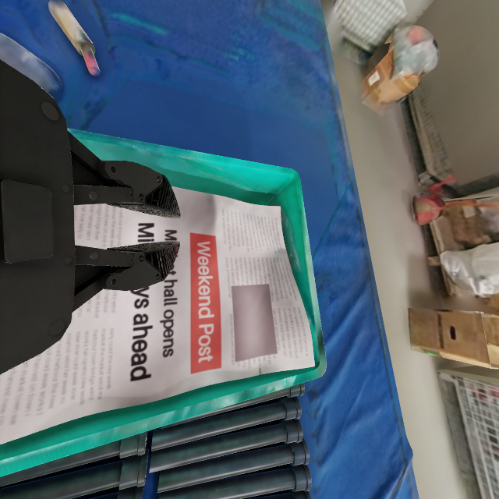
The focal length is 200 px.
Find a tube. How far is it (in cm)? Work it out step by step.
Position in the image: (205, 424)
Edges: (152, 440), (284, 407)
Size in the image = sqrt((284 - 152)**2 + (440 - 407)**2) = 136 px
True size ~ 21.6 cm
Distance = focal length * true size / size in the image = 200 * 21.6 / 136 = 31.8 cm
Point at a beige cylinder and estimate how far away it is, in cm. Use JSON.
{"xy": [81, 36], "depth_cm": 35.6}
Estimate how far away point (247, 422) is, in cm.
32.7
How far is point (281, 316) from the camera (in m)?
0.262
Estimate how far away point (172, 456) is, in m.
0.284
